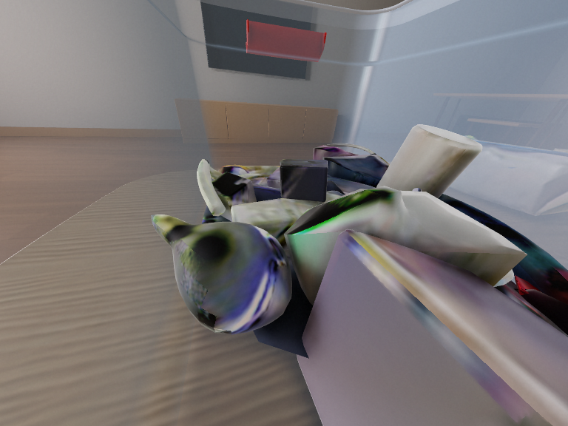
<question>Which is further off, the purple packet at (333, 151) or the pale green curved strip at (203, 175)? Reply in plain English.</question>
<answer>My answer is the purple packet.</answer>
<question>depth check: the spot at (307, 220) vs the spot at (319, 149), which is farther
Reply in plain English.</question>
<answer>It's the spot at (319, 149).</answer>
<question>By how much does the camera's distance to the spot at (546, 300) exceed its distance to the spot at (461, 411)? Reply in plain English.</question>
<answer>That's about 0.050 meters.</answer>
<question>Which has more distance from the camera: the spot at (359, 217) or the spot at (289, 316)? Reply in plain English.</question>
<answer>The spot at (289, 316) lies farther out.</answer>
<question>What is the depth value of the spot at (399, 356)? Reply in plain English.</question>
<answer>It's about 0.031 meters away.</answer>
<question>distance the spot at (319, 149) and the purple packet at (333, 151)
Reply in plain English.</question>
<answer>About 0.017 meters.</answer>
